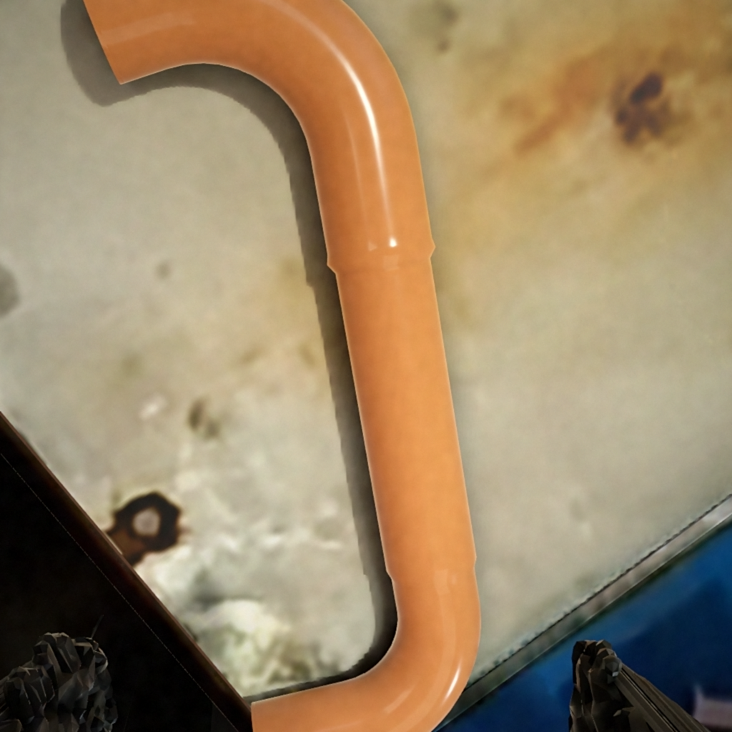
Align with the point at 425,407: left or right?
right
Compute the lateral displacement of the point at 109,8 from the center of the fingertips. In centimeters, please. Roughly is fine.
5 left
I'd like to know the vertical offset, gripper frame, from my fingers' line to the orange handle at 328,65. In centimeters, please. Roughly is fine.
6 up
How far is the fingertip position from the point at 324,727 (centimeters)? Roughly is fine. Leave out the unit.
12
Teleop check — nudging the hand 25 centimeters forward, would it still be short of the point at 109,8?
no
